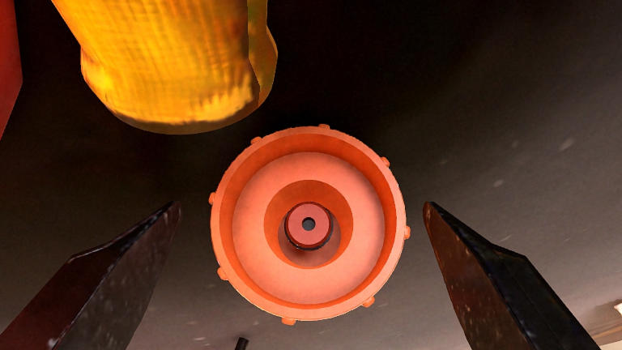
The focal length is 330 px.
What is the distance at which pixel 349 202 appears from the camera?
118 millimetres

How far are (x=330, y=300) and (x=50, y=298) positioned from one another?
74mm

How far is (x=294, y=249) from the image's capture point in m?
0.14

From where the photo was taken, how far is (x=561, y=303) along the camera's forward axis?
64mm

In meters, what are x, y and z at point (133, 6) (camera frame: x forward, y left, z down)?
(0.043, 0.023, -0.022)

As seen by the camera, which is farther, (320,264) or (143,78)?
(320,264)

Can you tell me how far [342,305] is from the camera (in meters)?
0.09

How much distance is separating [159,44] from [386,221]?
8.8 centimetres

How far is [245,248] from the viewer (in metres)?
0.11

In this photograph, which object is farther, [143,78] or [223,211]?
[223,211]

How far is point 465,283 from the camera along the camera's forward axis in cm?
8.1

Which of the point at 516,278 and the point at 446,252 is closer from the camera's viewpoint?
the point at 516,278

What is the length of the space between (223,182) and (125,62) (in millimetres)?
57

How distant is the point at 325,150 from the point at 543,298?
7.7 cm

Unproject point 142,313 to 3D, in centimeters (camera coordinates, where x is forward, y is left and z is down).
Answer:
(8.5, 4.4, 3.6)

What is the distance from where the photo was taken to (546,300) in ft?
0.21

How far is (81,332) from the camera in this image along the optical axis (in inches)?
2.46

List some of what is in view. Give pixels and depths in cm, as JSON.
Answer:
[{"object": "orange adapter cap", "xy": [323, 226], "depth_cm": 11.8}]
